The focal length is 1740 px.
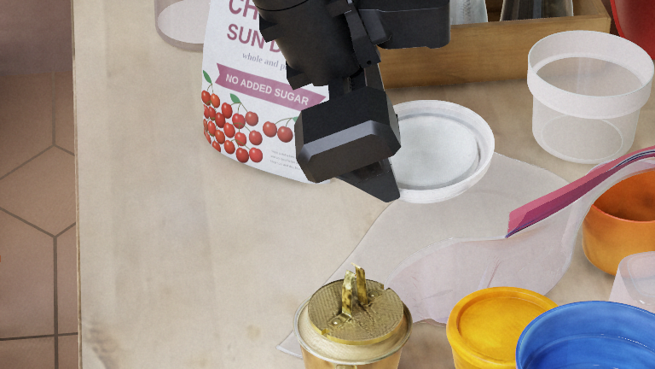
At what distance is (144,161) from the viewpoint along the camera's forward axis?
131.0 cm

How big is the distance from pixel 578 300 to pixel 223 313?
0.241 metres

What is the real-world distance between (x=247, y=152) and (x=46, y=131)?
5.526ft

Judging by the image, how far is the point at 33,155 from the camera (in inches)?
113.27

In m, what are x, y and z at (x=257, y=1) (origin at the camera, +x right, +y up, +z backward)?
(-0.043, 0.112, -1.063)

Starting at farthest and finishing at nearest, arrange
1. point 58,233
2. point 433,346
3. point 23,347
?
point 58,233 > point 23,347 > point 433,346

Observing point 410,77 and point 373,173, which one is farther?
point 410,77

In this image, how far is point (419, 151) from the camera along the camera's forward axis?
3.839 ft

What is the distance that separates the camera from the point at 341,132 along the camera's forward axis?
1.043m

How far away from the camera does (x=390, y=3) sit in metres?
1.072

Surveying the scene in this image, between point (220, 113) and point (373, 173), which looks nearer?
point (373, 173)

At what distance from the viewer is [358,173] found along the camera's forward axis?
3.629 ft

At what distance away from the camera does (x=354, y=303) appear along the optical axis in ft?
3.486

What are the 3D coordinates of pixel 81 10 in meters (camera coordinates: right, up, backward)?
(-0.210, 0.148, -1.488)

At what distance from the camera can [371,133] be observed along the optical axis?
103.9 centimetres

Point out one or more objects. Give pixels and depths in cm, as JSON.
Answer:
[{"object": "frosted round tub", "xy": [592, 90], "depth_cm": 135.8}, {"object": "gold cup", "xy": [382, 363], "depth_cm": 105.2}, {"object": "gold disc", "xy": [367, 322], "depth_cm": 104.8}]

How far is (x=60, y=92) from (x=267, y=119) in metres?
1.799
